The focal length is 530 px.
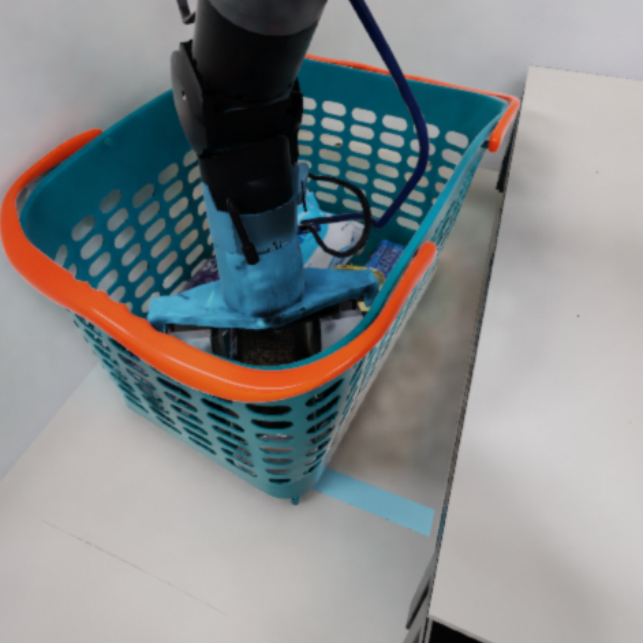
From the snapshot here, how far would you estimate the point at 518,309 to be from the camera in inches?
14.10

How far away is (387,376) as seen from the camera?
1.640ft

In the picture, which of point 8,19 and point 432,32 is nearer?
point 8,19

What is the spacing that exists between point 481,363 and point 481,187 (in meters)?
0.44

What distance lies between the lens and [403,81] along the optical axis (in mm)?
260

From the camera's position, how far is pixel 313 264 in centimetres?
53.1

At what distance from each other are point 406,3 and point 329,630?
0.63 metres

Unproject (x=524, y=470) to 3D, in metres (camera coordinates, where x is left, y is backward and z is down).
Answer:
(-0.100, -0.287, 0.071)

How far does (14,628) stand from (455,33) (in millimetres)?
698

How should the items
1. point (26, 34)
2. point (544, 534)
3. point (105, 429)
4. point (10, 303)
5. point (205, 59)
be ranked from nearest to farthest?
point (205, 59), point (544, 534), point (26, 34), point (10, 303), point (105, 429)

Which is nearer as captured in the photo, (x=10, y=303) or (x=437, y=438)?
(x=10, y=303)

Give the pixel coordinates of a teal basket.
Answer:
[93,174]

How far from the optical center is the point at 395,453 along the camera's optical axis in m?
0.45

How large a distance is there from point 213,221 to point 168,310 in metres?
0.08

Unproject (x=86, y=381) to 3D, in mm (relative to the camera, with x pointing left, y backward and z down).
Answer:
(213, -481, 52)

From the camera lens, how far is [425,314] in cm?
55.0

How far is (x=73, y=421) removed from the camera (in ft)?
1.50

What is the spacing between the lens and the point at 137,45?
1.317 feet
